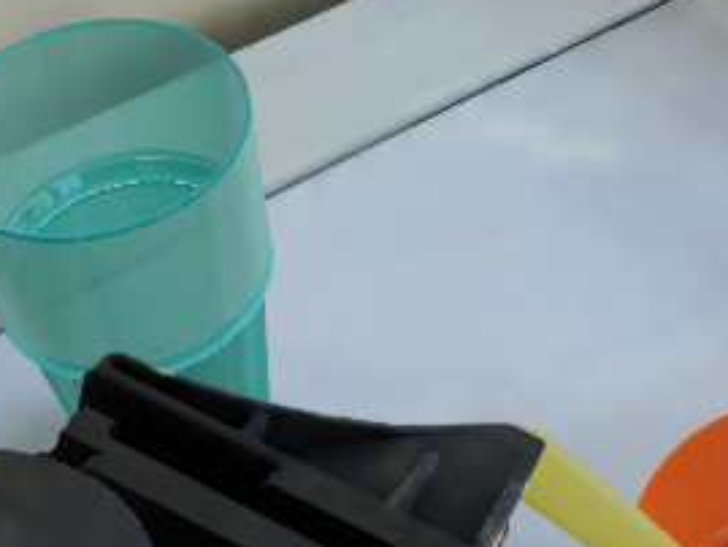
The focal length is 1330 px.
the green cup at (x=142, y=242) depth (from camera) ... 13.2 in
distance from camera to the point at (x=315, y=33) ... 23.3 in
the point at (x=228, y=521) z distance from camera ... 11.1 in
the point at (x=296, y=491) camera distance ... 11.4 in
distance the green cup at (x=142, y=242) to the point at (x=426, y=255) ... 7.3 in
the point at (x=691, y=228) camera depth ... 19.8 in
